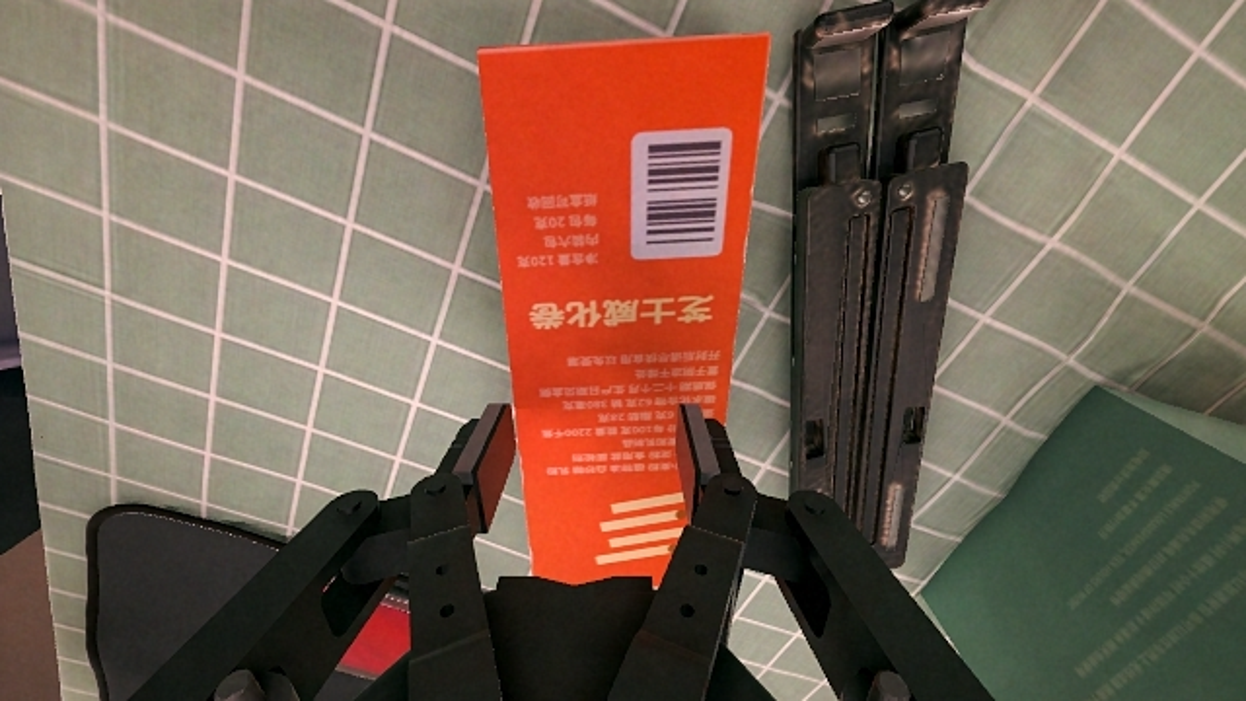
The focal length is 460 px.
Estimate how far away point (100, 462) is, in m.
0.25
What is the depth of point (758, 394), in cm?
23.1
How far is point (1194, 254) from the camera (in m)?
0.20
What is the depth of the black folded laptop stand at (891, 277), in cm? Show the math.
Physical size ≈ 6.5 cm
Edge pixels: (790, 265), (949, 285)
Size in the image = sqrt((949 - 790)^2 + (285 - 265)^2) = 160 px
Distance = focal length * physical size / size in the image = 460 * 6.5 / 160 = 18.7 cm
